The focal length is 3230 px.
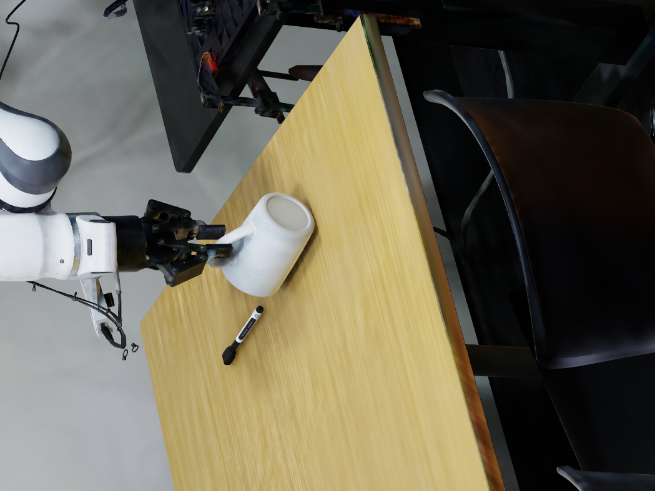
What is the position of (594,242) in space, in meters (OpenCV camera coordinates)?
(0.322, -0.004, 3.908)

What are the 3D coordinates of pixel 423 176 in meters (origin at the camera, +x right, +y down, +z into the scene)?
(0.162, -0.116, 5.429)

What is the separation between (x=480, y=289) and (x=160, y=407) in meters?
0.821

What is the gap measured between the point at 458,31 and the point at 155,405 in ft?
2.397

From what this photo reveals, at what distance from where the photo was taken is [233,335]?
450.0 cm

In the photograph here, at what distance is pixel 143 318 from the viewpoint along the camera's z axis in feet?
15.640

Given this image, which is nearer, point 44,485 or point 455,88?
point 44,485

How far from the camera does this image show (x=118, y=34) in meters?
5.321

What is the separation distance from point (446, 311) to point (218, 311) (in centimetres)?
62.1

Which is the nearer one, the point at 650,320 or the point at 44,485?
the point at 650,320

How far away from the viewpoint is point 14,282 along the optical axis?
4924 mm

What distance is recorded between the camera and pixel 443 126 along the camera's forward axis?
18.086ft

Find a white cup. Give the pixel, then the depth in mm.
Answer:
[273, 233], 4266 mm

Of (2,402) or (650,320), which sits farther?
(2,402)

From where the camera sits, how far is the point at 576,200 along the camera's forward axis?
3.945 meters

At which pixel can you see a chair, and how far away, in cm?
(635, 382), 423.3 cm

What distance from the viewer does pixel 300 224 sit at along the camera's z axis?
4.290 metres

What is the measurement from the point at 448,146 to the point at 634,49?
647 millimetres

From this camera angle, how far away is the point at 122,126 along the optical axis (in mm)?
5205
